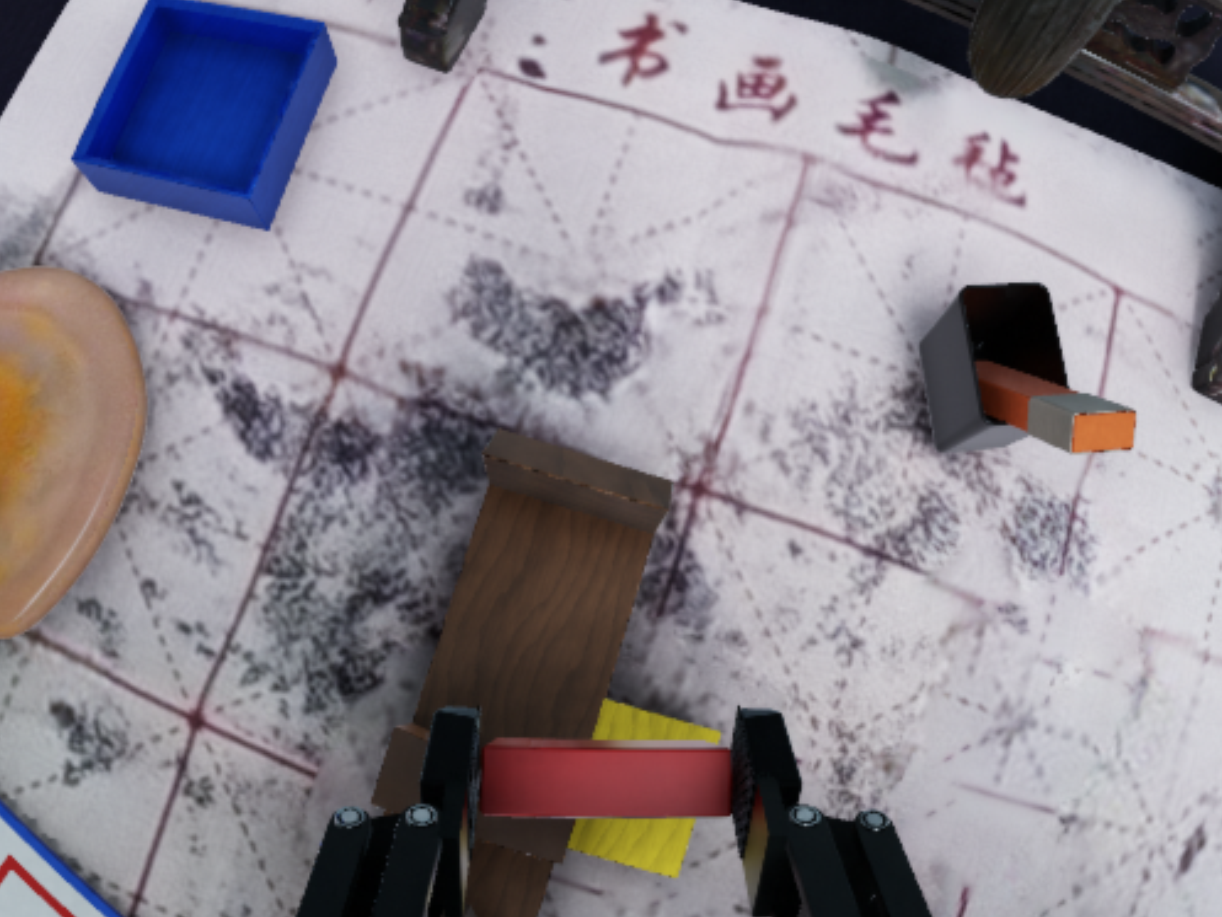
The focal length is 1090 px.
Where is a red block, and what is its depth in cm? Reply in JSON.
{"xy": [520, 792], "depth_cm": 17.4}
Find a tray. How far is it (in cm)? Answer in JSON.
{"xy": [190, 89], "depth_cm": 30.2}
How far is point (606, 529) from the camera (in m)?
0.263
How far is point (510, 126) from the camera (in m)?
0.309
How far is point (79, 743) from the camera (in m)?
0.261
